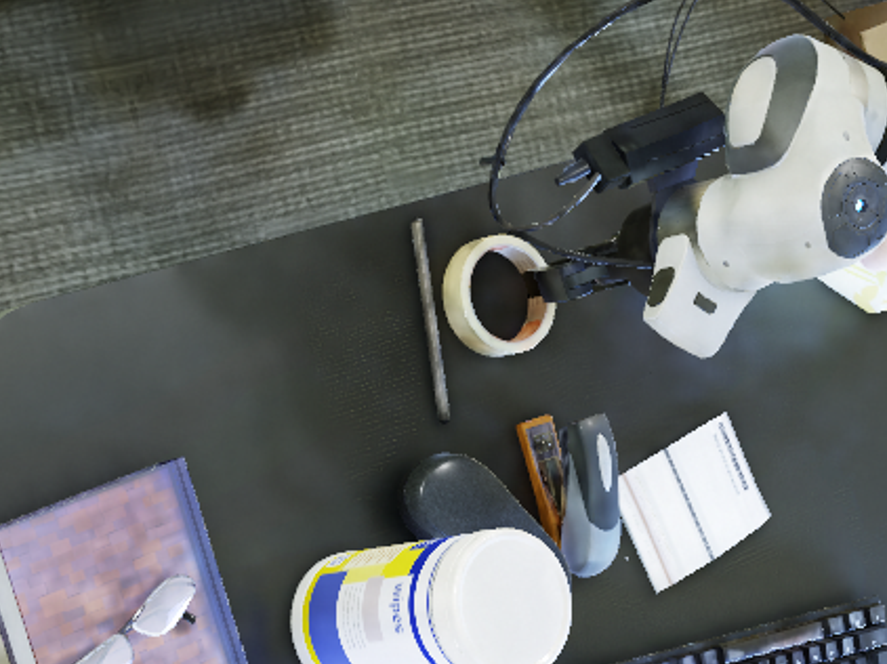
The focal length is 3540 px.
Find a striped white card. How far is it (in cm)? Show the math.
Pixel: (711, 467)
Endpoints: (660, 451), (721, 552)
Apparent size = sqrt((721 - 660)**2 + (552 - 451)**2) = 118 px
Real size ~ 10.0 cm
Depth = focal length * real size / apparent size = 3540 * 10.0 / 118 = 300.0 cm
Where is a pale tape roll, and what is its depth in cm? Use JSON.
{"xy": [457, 280], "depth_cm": 276.0}
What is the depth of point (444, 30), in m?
3.713
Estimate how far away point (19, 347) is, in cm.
254.7
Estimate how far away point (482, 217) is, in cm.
280.4
